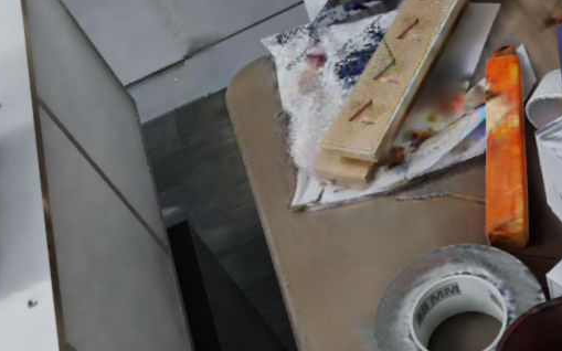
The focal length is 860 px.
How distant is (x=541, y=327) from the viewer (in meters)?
0.458

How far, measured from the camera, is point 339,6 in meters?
0.833

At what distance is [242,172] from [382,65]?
1139 millimetres

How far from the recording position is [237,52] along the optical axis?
2.029 m

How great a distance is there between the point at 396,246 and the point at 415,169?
6.6 cm

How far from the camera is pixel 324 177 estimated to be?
2.387 feet

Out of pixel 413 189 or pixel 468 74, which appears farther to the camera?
pixel 468 74

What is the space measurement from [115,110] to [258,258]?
25.30 inches

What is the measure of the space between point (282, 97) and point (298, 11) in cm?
124.9

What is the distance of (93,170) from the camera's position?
2.985 ft

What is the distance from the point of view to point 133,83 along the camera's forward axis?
2.064 metres

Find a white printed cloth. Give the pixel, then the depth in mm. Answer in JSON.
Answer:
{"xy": [345, 52], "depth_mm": 810}

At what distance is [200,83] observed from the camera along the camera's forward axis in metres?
2.040

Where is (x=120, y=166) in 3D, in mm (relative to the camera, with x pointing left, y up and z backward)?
(192, 11, -1025)

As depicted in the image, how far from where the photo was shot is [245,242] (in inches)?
68.06

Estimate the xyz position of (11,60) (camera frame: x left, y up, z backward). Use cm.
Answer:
(27.5, 11.7, -87.4)

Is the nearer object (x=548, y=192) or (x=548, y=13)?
(x=548, y=192)
